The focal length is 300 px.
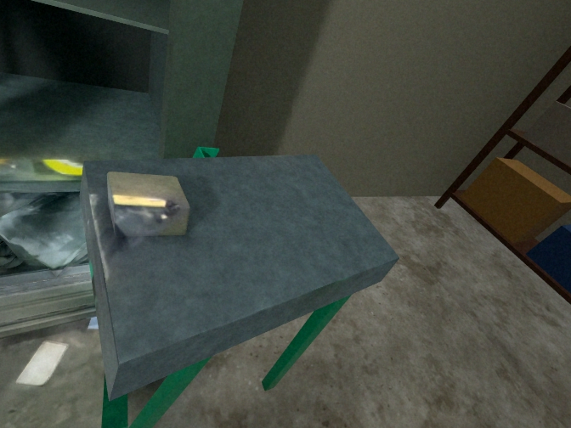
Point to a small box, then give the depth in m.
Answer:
[132, 211], 0.283 m

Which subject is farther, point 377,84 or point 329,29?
point 377,84

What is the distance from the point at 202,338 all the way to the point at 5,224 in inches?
23.72

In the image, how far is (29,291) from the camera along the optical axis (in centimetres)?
58.4

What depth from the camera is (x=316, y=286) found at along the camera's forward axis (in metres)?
0.335

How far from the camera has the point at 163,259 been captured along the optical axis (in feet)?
0.966

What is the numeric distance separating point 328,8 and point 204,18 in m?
0.693

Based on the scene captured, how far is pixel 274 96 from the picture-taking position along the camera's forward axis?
3.514ft

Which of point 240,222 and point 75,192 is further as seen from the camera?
point 75,192

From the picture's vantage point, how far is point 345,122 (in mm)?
1292

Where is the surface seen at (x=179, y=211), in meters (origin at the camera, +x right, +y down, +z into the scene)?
(-0.107, -0.003, 0.302)

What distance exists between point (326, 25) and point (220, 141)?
518mm

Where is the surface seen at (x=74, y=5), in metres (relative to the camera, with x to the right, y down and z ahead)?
(-0.256, -0.252, 0.374)

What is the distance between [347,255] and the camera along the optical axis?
1.299 ft

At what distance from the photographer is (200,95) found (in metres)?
0.477

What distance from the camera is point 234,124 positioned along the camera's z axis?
3.552 ft

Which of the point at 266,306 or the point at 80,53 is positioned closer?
the point at 266,306

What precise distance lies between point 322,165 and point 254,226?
251mm
